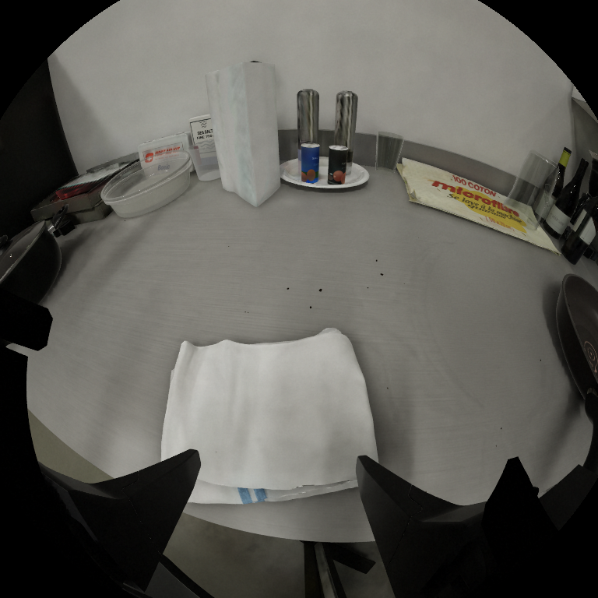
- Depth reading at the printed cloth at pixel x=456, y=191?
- around 20.8 in
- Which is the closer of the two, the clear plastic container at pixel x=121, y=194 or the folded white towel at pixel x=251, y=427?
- the folded white towel
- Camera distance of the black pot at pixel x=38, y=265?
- around 10.7 in
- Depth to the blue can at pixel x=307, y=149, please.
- around 17.6 in
